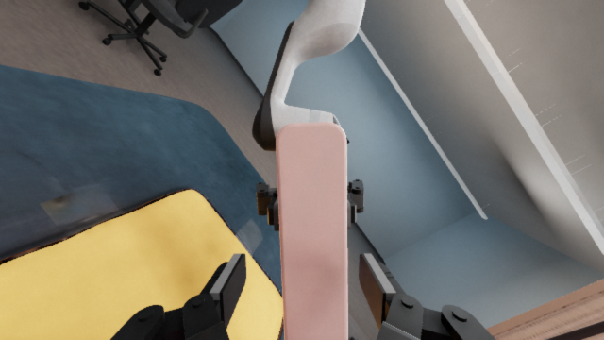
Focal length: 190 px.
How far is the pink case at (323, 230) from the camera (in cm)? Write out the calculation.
True size ≈ 5.0 cm
Edge pixels: (279, 231), (347, 230)
Apparent size = √((347 − 279)² + (231 − 230)²) = 68 px
Distance from the camera = focal length × true size ÷ apparent size = 190 × 5.0 ÷ 68 = 14.0 cm
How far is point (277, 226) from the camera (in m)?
0.149
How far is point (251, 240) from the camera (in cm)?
39.9
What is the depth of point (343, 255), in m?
0.143
